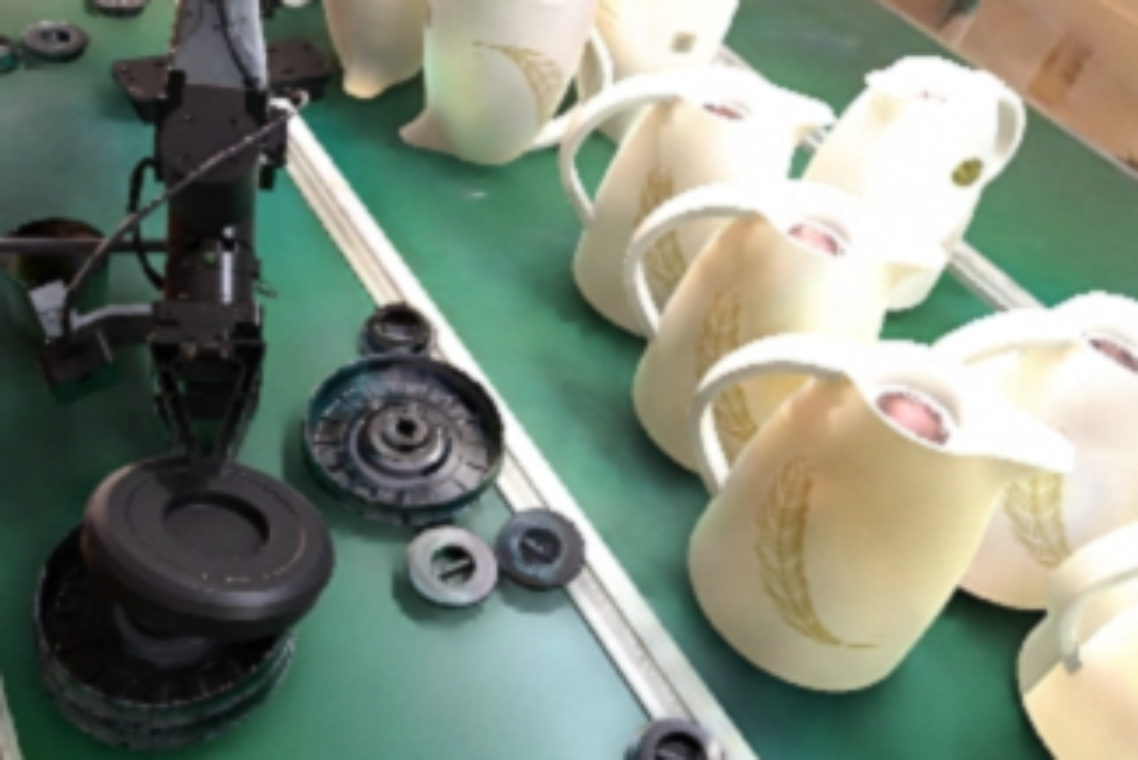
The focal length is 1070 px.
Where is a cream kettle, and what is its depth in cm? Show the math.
Position in the image: (845, 548)
Edge pixels: (711, 621), (948, 355)
Size in pixels = sqrt((948 - 711)^2 + (621 - 355)^2) = 356 px
Real size: about 21.6 cm
Distance = focal length * real size / size in pixels = 1070 * 21.6 / 356 = 64.9 cm
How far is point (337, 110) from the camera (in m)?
1.055
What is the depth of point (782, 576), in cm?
62.1
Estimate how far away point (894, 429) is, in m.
0.565
